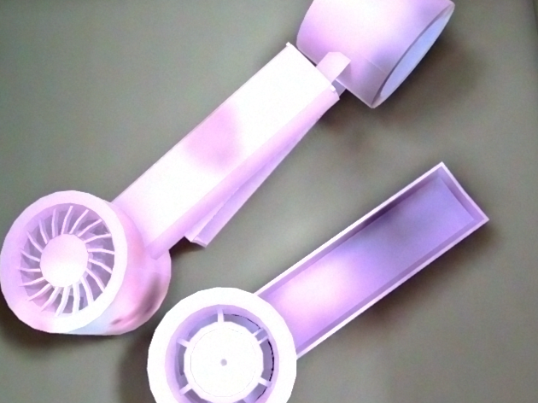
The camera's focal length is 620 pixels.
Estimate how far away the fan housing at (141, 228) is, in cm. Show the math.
Actual size ≈ 15.5 cm
Edges: (12, 310), (316, 119)
Size in the image = √((316 - 12)² + (310 - 119)²) = 359 px
Distance = focal length × actual size / size in the image = 620 × 15.5 / 359 = 26.8 cm
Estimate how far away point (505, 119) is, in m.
0.321
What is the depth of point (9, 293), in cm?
26.1
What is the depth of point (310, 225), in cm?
31.2
